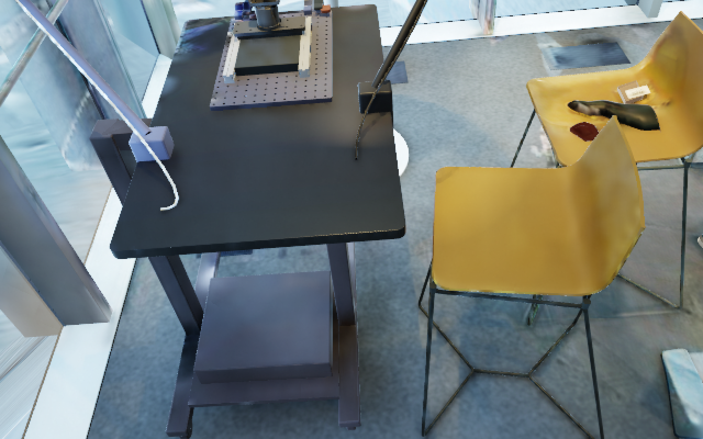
Operator: The yellow chair seen at (595, 203) to the dark elongated curved tube seen at (631, 116), how far? Measure in cm.
Robot: Close to 46 cm.
Operator: I'm wondering how far the small box seen at (627, 94) is from the spot at (181, 40). Measure in cm.
Robot: It's about 139 cm.
Operator: Is distance camera to the small box seen at (627, 94) smaller than 300 cm?
Robot: Yes.
Operator: Determine the distance from the spot at (137, 107) to the spot at (454, 205). Measure in cm.
Robot: Looks like 182 cm.
